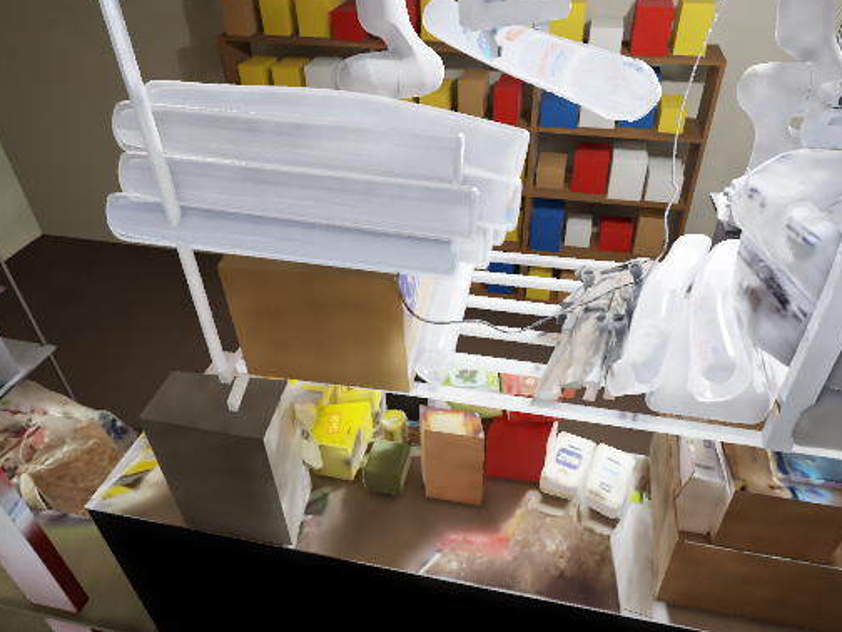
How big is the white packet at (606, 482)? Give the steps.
Actual span ≈ 16.8 cm
Edges: (598, 511), (617, 449)
Span in pixels = √((617 − 598)² + (511 − 449)²) = 65 px
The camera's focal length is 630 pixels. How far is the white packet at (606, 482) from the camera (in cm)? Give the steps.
Depth = focal length × actual span ÷ span in pixels = 630 × 16.8 ÷ 65 = 162.8 cm
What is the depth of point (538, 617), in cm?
145.5
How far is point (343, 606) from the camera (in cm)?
162.6
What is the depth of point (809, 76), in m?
1.338
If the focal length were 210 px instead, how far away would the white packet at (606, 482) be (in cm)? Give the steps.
Depth = focal length × actual span ÷ span in pixels = 210 × 16.8 ÷ 65 = 54.3 cm
